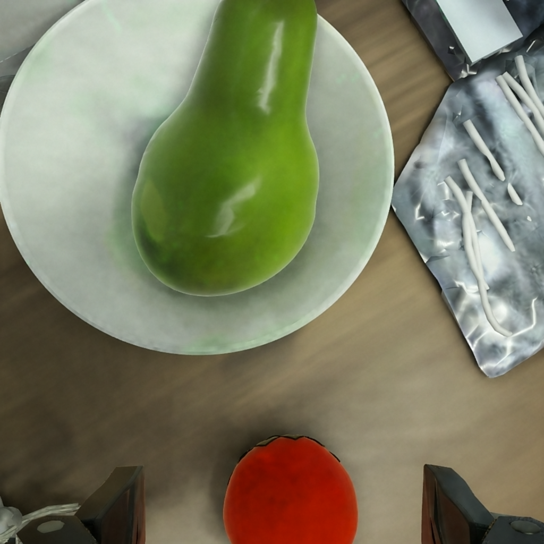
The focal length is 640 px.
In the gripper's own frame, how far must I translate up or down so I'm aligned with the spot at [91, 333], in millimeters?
Move 33 mm up.

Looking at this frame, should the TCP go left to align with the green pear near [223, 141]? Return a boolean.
true

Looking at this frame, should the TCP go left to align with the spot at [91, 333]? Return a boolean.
true

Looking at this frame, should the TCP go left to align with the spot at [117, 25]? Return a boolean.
true

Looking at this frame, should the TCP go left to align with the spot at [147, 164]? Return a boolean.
true

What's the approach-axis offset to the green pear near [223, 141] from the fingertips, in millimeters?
21 mm.

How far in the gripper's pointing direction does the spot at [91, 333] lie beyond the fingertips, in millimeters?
About 76 mm along the axis.

